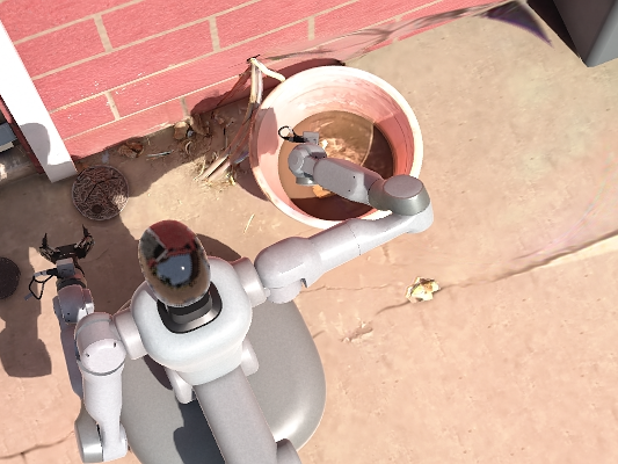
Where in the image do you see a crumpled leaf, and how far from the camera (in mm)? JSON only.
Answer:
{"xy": [420, 295], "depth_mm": 3926}

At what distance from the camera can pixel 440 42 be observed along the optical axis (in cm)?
412.8

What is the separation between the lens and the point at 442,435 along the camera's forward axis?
3839mm

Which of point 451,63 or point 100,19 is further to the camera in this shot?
point 451,63

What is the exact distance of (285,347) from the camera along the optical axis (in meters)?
3.636

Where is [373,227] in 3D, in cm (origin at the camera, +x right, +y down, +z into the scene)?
(14.8, -0.9, 320.4)

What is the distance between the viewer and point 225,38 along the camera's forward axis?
11.894 ft

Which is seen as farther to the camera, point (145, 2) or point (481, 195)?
point (481, 195)

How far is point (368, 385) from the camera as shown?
12.709 ft

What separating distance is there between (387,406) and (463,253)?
0.485 m

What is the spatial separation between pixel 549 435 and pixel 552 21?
3.997 ft

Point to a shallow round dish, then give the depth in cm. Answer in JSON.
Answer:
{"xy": [114, 194], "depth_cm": 398.9}

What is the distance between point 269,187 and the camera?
3.815 m

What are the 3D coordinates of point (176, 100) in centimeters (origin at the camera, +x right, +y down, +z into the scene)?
(-36.6, -36.5, 389.4)

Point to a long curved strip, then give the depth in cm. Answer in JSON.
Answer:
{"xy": [254, 77], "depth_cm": 383.9}

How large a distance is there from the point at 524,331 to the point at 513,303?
8.4cm

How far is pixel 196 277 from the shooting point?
2784mm

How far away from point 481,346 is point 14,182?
1.400 metres

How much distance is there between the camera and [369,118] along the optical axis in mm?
4048

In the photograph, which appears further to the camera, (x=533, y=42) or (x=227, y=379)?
(x=533, y=42)
